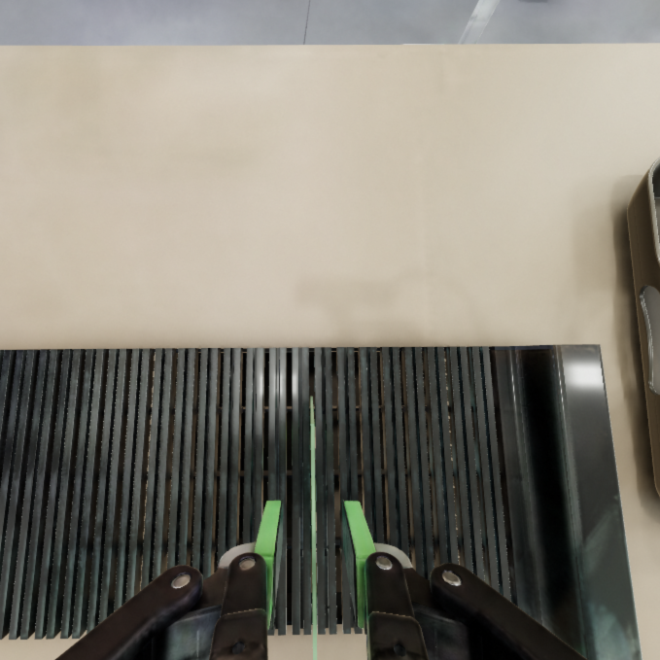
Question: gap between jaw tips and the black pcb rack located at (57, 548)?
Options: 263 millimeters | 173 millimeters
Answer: 173 millimeters

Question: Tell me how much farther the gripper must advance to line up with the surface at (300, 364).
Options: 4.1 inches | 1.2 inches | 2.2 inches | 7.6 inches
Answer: 2.2 inches

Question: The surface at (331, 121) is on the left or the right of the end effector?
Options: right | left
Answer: right

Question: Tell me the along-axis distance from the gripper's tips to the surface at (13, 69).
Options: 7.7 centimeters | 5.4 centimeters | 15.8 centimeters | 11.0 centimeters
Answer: 7.7 centimeters

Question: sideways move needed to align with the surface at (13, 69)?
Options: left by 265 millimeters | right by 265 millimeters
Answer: left by 265 millimeters

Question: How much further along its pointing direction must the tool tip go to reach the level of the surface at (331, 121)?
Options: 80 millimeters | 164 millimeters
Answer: 80 millimeters

